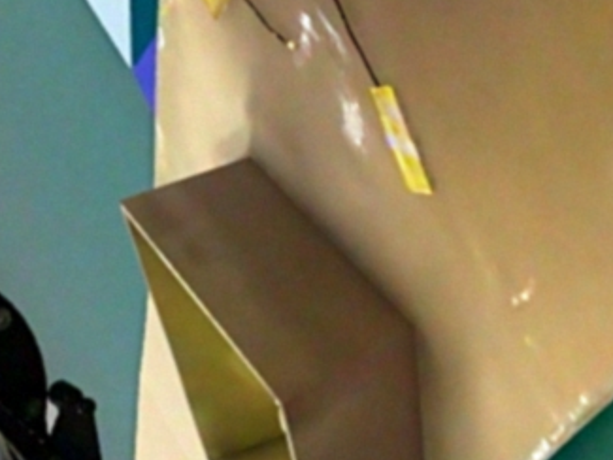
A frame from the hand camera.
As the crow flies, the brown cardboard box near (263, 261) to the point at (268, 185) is 2.0 inches.
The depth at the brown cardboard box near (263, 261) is 25.5 inches.
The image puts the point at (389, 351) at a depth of 23.9 inches.
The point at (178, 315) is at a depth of 29.4 inches.
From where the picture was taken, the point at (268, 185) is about 27.0 inches away.
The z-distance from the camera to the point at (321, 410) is 23.6 inches.
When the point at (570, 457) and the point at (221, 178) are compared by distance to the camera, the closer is the point at (570, 457).
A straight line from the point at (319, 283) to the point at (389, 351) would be 1.8 inches long.
